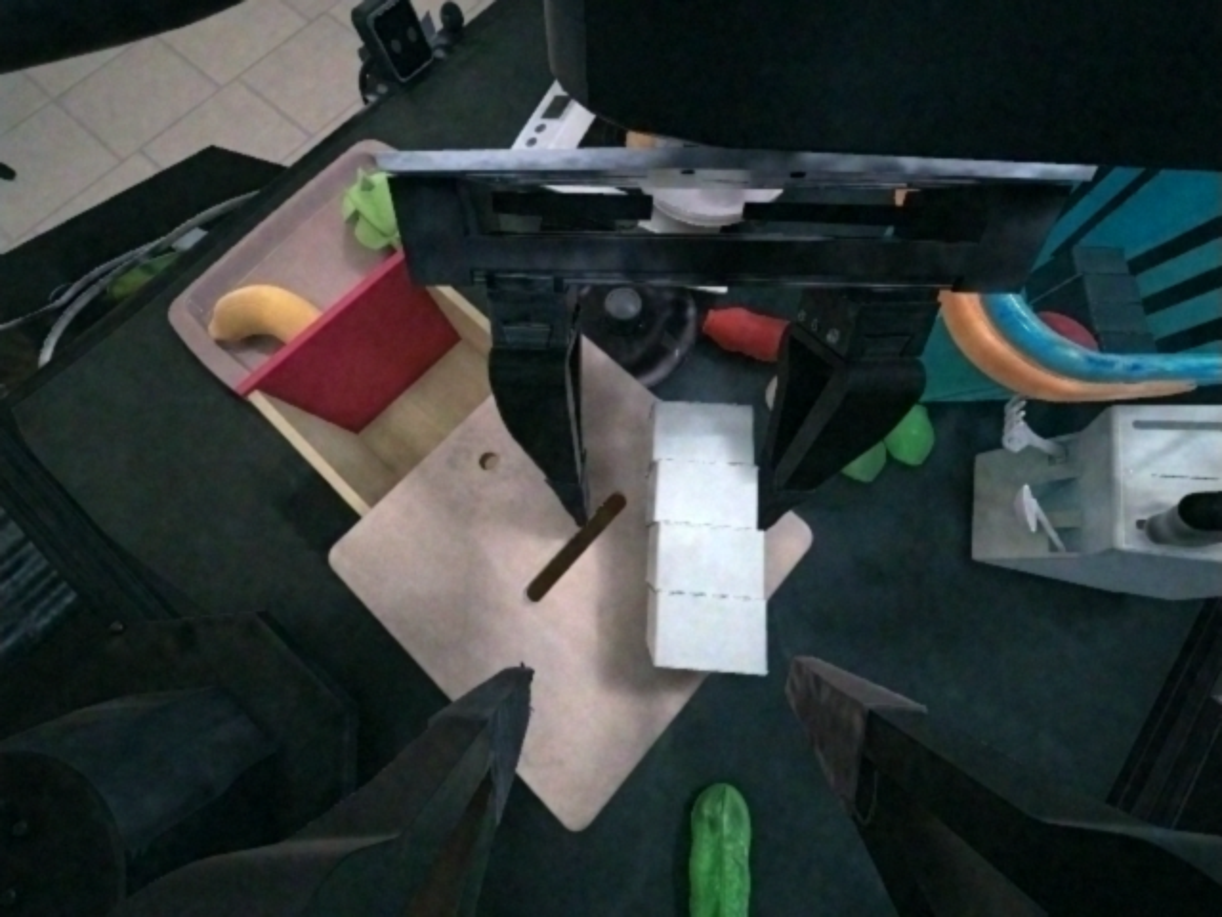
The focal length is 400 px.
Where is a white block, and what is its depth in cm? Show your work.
Position in the image: (669, 425)
Endpoints: (647, 439), (753, 436)
Size in the image = √((753 − 647)² + (439 − 436)²) = 106 px
Actual size ≈ 3.7 cm
Depth = focal length × actual size / size in the image = 400 × 3.7 / 106 = 14.0 cm
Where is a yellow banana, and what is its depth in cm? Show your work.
Position in the image: (245, 310)
Endpoints: (264, 334), (267, 285)
Size in the image = √((267 − 264)² + (334 − 285)²) = 49 px
Actual size ≈ 3.3 cm
Depth = focal length × actual size / size in the image = 400 × 3.3 / 49 = 26.9 cm
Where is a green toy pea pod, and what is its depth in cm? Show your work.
Position in the image: (713, 860)
Endpoints: (691, 850), (747, 850)
Size in the image = 747 − 691 = 56 px
Actual size ≈ 3.1 cm
Depth = focal length × actual size / size in the image = 400 × 3.1 / 56 = 22.1 cm
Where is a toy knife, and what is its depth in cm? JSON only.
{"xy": [1201, 518], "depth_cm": 13.4}
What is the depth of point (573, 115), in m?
0.317
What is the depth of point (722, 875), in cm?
21.3
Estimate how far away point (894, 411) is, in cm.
11.1
